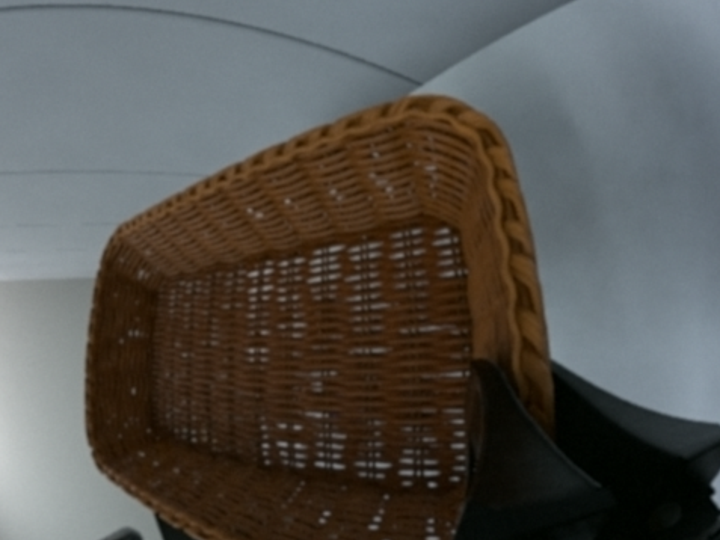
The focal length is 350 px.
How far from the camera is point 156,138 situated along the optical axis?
0.43 metres

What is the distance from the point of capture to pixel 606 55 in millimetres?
175

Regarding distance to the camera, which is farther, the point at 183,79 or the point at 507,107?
the point at 183,79

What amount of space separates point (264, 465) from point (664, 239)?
27.9 cm

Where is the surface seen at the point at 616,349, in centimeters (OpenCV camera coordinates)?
(17.6, 5.4, 18.9)

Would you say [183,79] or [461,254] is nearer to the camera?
[461,254]

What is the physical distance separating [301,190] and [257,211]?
0.03 m

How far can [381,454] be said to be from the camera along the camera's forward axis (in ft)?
0.47

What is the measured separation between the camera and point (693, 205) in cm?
14.2

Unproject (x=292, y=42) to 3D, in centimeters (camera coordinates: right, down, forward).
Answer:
(-6.8, -22.8, 29.2)

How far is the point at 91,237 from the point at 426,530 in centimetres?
121.8

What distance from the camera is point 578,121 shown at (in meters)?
0.20

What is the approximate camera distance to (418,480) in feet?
0.44

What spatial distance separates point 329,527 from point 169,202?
0.649 feet

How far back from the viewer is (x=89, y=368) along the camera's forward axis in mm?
201

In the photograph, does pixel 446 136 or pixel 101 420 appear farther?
pixel 101 420

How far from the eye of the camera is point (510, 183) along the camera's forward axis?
0.10 meters

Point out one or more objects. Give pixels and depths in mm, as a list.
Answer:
- brown wicker basket [462,162]: 128 mm
